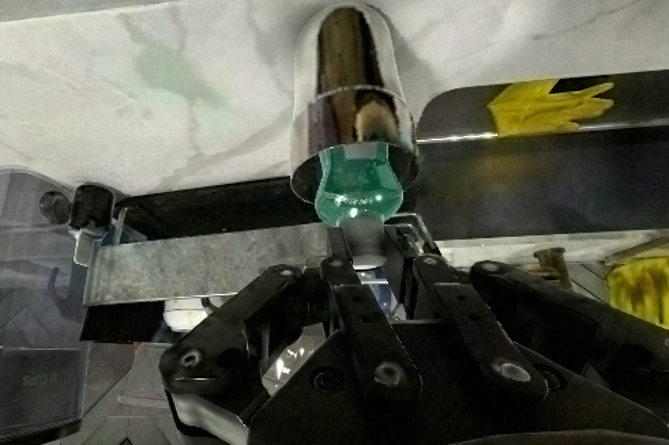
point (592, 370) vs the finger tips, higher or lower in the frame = lower
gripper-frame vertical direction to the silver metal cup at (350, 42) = up
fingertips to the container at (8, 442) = 33.0 cm
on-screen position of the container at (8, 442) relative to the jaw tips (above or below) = below
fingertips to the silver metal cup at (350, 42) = 10.4 cm
